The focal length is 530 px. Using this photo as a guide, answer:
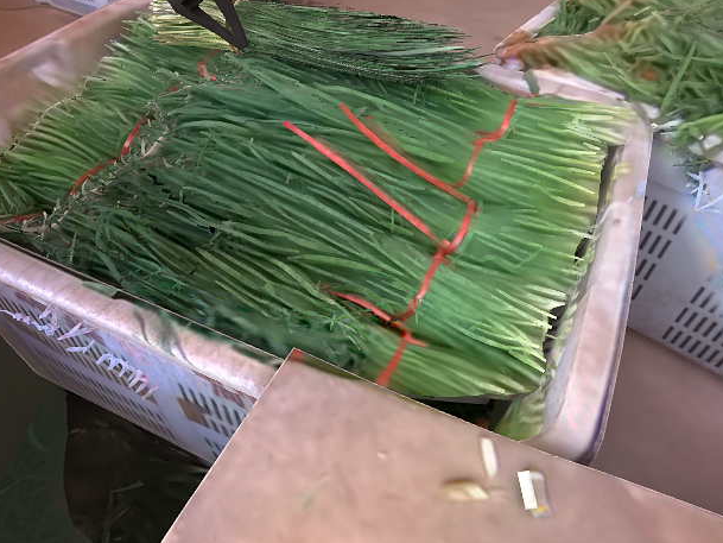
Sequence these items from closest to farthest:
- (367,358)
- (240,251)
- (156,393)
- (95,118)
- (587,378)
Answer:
(587,378) < (367,358) < (240,251) < (156,393) < (95,118)

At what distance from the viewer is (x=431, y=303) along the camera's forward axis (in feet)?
1.431

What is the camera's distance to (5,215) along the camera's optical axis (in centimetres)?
51.8

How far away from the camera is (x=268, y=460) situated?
281 mm

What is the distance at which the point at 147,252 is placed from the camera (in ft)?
1.472

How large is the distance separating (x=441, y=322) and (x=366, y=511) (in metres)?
0.199

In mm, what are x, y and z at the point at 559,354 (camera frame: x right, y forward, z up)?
(148, 397, -62)

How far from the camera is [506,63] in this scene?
0.656m

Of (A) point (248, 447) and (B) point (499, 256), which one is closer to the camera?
(A) point (248, 447)

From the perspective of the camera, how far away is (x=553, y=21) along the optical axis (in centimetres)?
73.0

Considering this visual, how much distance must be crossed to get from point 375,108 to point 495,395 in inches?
12.56

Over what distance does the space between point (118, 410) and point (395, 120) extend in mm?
461

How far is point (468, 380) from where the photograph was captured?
39.3cm

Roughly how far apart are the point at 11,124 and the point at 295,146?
345 millimetres

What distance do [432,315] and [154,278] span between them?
0.229 meters

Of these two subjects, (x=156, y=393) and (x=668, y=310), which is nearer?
(x=156, y=393)

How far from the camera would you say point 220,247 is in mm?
462

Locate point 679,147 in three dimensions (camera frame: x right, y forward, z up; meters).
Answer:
(0.344, 0.574, 0.133)

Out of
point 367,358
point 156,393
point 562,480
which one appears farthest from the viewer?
point 156,393

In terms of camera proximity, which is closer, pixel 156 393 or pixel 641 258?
pixel 156 393

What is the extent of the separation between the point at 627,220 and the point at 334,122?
279 mm

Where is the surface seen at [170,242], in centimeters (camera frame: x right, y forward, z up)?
(-16.1, 45.3, 2.4)

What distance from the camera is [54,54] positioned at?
0.631 metres
